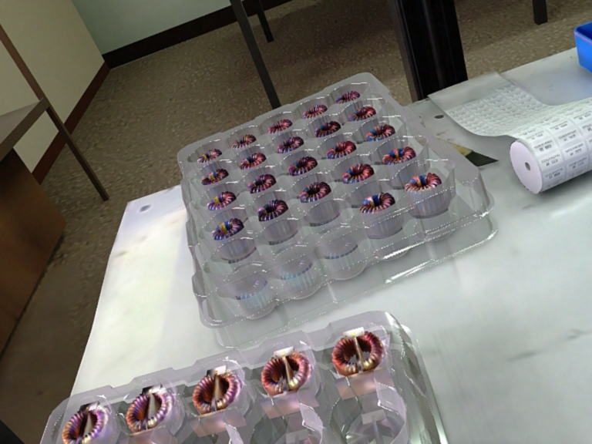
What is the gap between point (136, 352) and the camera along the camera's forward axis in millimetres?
530

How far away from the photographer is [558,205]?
19.58 inches

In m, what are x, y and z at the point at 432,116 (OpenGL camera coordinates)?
(0.161, 0.124, -0.689)

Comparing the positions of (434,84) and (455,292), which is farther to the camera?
(434,84)

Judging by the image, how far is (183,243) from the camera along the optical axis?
2.134ft

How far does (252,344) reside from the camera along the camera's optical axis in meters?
0.488

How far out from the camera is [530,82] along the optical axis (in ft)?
2.219

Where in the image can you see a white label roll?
[553, 131]

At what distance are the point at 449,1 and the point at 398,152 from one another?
1.992 ft

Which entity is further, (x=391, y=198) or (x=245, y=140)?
(x=245, y=140)

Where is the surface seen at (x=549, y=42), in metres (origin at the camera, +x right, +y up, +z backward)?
(1.015, 0.718, -2.339)

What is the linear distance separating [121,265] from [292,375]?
1.170ft

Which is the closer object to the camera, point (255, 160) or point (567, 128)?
point (567, 128)

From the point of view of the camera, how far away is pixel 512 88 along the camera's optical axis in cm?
67.4

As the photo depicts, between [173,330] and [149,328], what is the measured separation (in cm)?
2.9

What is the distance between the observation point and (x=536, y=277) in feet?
1.452

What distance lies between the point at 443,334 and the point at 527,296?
0.068 meters

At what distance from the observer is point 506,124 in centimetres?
59.5
